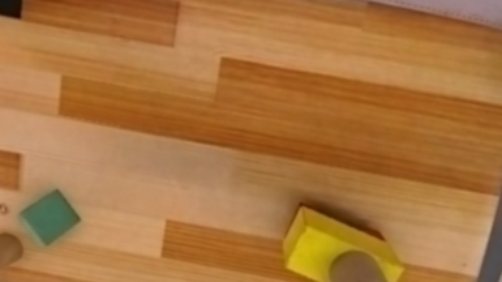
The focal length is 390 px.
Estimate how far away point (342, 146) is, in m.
0.263
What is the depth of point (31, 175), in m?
0.280
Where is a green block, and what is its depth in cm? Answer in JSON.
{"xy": [46, 212], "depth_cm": 27.3}
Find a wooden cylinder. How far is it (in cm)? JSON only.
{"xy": [346, 265], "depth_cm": 20.3}
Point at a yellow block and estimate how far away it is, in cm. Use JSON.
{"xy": [326, 238], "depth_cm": 21.5}
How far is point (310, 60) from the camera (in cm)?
25.3
